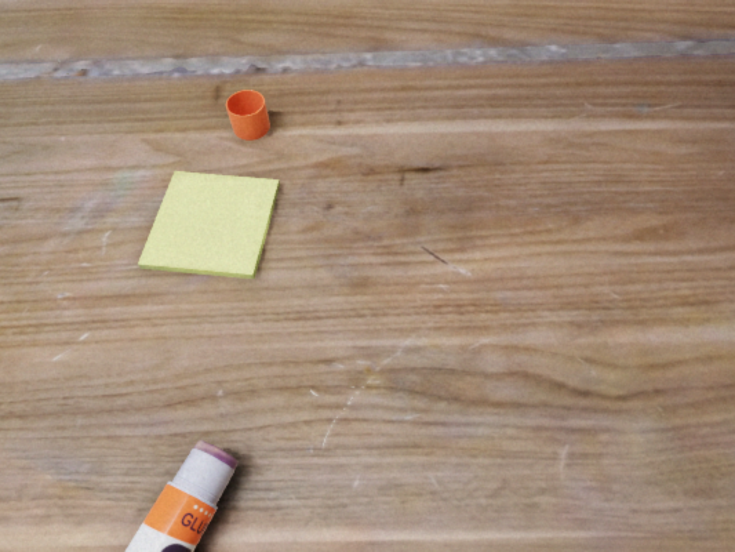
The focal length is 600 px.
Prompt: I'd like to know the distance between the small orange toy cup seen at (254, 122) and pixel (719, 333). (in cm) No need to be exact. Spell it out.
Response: thirty-three centimetres

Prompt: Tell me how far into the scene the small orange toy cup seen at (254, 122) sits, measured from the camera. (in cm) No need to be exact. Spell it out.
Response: forty-three centimetres

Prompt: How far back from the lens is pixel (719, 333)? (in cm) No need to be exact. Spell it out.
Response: thirty-five centimetres

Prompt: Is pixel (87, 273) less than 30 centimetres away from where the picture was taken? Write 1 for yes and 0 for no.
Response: 0

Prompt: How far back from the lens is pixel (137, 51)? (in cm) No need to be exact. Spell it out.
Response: fifty-one centimetres

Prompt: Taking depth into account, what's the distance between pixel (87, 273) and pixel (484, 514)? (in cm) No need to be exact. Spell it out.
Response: twenty-eight centimetres

